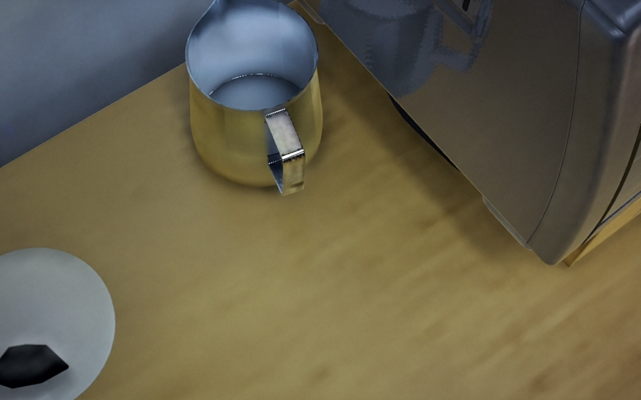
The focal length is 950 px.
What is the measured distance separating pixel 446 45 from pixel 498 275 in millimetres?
169

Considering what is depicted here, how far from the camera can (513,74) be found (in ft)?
1.22

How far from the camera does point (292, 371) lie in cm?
50.2

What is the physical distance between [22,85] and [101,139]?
0.06m

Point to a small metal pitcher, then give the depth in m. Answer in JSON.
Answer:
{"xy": [265, 132], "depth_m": 0.489}

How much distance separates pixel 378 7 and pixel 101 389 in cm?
24.3

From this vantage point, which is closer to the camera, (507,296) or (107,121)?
(507,296)

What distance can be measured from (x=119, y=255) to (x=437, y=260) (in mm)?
176

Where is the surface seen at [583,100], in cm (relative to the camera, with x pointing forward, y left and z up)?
(34.1, -9.5, 3.6)

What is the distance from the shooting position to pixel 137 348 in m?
0.51

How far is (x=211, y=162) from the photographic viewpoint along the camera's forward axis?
53.3 centimetres

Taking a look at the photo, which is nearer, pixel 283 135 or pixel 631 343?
pixel 283 135

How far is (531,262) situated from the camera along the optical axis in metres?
0.53

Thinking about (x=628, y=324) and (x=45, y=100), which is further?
(x=45, y=100)

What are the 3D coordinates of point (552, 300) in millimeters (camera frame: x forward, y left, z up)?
(522, -127, -55)

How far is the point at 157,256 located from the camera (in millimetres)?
525

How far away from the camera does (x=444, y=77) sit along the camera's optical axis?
42.3cm

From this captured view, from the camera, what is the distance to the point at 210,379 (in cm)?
50.0
